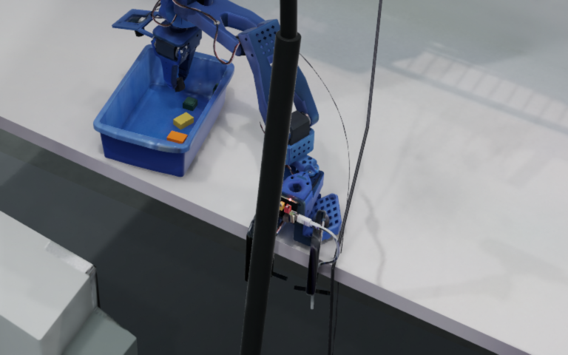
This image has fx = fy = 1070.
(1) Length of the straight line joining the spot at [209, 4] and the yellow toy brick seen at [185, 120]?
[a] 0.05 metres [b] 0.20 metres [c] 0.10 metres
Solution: [b]
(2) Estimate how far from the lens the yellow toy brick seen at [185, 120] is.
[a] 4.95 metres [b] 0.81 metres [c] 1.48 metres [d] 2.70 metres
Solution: [c]
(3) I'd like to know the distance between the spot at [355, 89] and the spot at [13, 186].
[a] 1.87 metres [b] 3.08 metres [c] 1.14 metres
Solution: [c]
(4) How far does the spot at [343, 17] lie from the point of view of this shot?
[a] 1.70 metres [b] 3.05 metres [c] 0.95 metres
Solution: [a]
